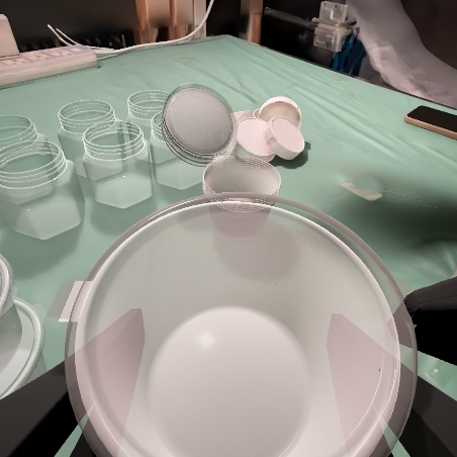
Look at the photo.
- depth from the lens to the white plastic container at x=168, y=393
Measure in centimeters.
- Its depth is about 5.9 centimeters.
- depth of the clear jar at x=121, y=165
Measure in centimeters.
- Its depth is about 28.7 centimeters.
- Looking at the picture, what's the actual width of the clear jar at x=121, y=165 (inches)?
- It measures about 2.3 inches.
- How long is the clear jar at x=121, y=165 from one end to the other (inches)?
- It comes to about 3.4 inches.
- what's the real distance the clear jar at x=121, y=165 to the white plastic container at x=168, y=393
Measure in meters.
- Looks like 0.256 meters.
